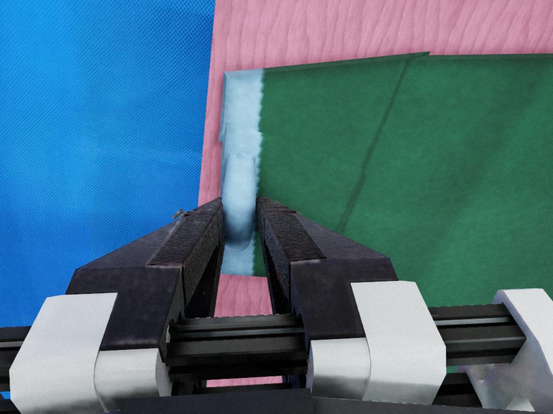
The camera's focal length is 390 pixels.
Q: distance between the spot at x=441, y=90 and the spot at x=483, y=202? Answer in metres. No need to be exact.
around 0.06 meters

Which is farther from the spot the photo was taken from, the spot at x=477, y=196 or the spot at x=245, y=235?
the spot at x=477, y=196

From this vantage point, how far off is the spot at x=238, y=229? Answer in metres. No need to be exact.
around 0.15 meters

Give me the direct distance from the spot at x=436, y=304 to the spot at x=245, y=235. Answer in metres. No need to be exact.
around 0.12 meters

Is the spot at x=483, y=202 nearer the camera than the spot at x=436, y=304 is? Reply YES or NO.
YES

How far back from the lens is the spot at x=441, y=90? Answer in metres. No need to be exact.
around 0.15 meters

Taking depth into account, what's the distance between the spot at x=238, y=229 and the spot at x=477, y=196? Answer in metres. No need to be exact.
around 0.11 meters

